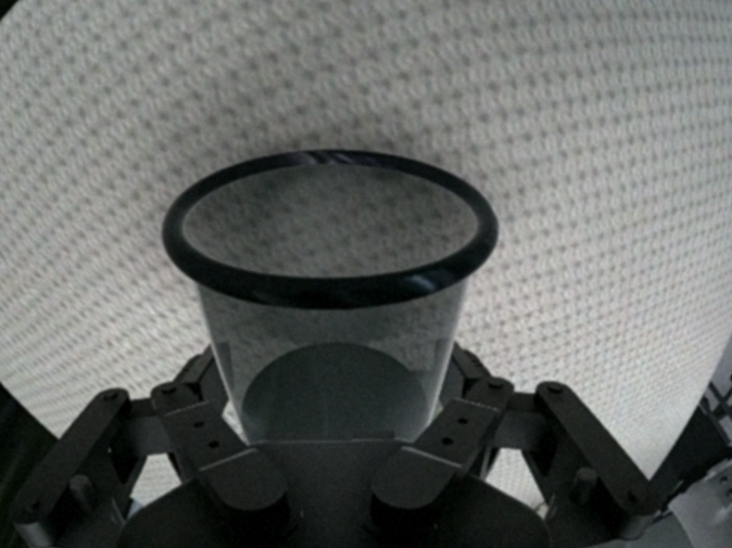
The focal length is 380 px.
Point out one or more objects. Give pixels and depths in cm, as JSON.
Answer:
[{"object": "black pen holder", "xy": [374, 323], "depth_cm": 7.5}]

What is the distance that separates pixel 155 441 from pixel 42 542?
5.2 centimetres

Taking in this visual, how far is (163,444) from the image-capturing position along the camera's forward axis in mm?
93

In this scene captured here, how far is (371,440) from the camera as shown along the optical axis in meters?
0.082

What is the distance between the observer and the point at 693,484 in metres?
0.434

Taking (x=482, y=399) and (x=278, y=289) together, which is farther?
(x=482, y=399)

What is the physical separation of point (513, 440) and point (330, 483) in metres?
0.063

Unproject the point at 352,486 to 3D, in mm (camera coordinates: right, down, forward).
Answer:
(-2, 42, 67)

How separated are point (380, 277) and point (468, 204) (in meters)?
0.052

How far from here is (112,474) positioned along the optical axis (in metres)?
0.073

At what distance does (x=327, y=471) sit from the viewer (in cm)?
7.1

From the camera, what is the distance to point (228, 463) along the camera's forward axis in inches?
2.35

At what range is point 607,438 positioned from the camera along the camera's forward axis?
0.074 meters

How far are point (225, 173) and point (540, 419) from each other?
12.4 cm

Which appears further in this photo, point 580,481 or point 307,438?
point 307,438

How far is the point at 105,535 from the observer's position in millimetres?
50

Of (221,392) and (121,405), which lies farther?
(221,392)

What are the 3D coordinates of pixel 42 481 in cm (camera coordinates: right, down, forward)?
(-7.0, 4.4, 5.1)
